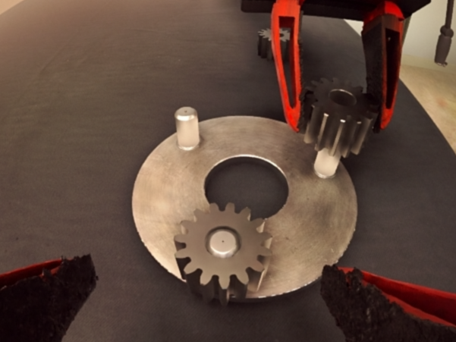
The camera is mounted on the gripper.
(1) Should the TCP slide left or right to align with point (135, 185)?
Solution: Confirmed: left.
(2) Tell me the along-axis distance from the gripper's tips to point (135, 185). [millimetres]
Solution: Approximately 92 mm.
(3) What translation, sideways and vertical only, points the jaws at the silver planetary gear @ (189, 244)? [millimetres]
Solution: 10 mm to the left and 6 mm up in the gripper frame.
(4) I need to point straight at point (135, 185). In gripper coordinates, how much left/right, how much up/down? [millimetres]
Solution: The sideways and vertical offset from the gripper's axis to point (135, 185) is 49 mm to the left and 29 mm up.
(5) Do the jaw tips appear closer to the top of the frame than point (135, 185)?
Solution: No.
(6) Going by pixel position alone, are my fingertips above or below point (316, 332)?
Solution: The fingertips appear above point (316, 332) in the picture.
